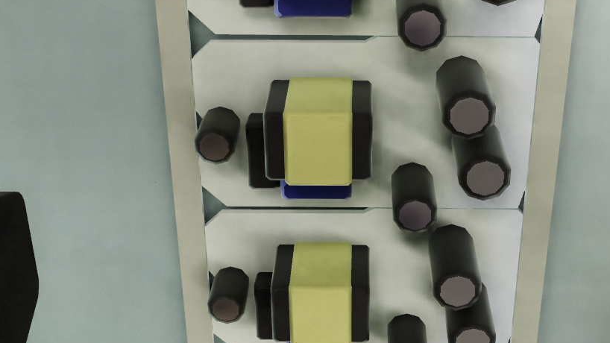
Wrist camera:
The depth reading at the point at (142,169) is 163 mm.
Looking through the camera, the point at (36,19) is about 152 mm away.
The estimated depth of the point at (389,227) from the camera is 162 mm.
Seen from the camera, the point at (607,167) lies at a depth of 158 mm.
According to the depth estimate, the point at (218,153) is 148 mm from the camera.
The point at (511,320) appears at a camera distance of 170 mm.
